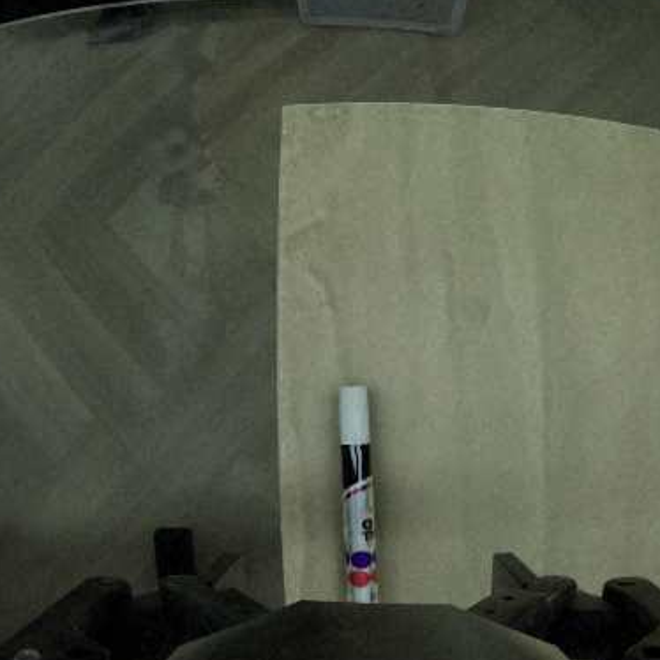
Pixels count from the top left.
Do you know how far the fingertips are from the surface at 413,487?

roughly 85 mm

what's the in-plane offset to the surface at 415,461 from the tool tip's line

right 24 mm, up 33 mm

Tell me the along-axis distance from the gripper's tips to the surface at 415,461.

roughly 80 mm

